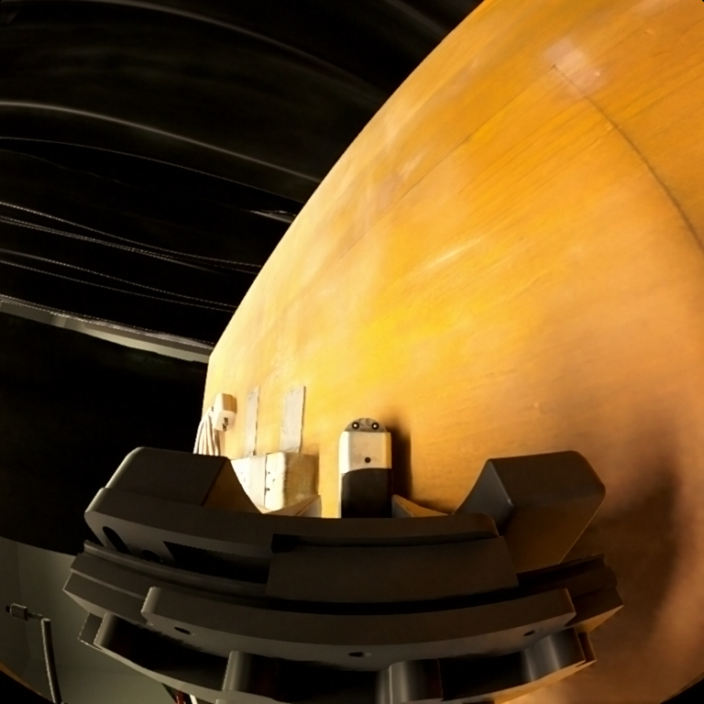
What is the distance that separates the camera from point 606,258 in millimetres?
90

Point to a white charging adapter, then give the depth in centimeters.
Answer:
[223,411], 47.6 centimeters

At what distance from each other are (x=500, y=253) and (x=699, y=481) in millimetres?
115

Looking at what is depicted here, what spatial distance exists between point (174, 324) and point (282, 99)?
69.1 cm

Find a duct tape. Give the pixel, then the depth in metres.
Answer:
(248, 431), 0.405 metres

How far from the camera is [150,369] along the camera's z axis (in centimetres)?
83.8

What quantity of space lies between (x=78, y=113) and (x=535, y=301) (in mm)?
507

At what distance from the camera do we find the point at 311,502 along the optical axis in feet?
0.410

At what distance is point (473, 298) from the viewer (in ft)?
0.467

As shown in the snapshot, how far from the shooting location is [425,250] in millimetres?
178

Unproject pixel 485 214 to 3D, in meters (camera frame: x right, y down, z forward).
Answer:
(0.063, -0.064, 0.143)

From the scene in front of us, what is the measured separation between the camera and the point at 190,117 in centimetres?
29.0

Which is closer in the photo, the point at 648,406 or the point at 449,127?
the point at 648,406

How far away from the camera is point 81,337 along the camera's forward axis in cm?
74.7

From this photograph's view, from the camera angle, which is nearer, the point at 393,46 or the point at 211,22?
the point at 211,22

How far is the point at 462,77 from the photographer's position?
172 mm

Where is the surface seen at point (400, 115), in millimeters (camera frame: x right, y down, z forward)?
(40, -198, 238)

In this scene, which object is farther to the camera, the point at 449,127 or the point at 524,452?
the point at 449,127

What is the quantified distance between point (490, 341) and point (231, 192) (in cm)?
39.8
